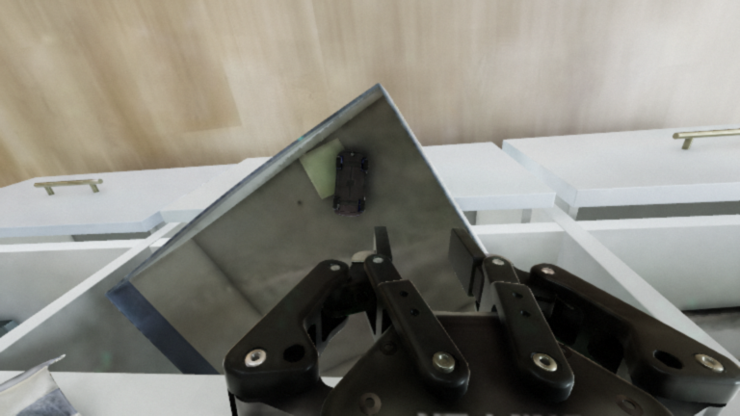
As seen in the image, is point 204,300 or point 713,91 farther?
point 713,91

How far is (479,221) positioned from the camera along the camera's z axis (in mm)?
587

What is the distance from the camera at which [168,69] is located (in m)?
0.659

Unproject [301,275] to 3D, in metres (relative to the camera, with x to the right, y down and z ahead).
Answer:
(-0.089, 0.087, 0.366)

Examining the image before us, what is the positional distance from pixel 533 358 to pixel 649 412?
2.6 centimetres

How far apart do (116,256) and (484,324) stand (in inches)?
19.09

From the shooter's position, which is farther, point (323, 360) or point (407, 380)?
point (323, 360)

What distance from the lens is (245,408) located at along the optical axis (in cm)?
7.2

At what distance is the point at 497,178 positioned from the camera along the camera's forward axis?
1.258 ft

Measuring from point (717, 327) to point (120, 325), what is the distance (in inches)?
27.96

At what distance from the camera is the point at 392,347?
0.264 ft

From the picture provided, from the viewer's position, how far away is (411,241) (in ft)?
1.098

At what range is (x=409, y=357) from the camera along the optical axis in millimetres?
76

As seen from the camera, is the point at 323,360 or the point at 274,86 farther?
the point at 274,86

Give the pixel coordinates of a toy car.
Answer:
[346, 164]

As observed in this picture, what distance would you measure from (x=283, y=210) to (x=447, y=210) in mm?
190

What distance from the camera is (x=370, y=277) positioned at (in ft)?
0.369

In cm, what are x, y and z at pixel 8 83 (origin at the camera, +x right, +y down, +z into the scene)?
(-89.6, -30.9, 70.4)
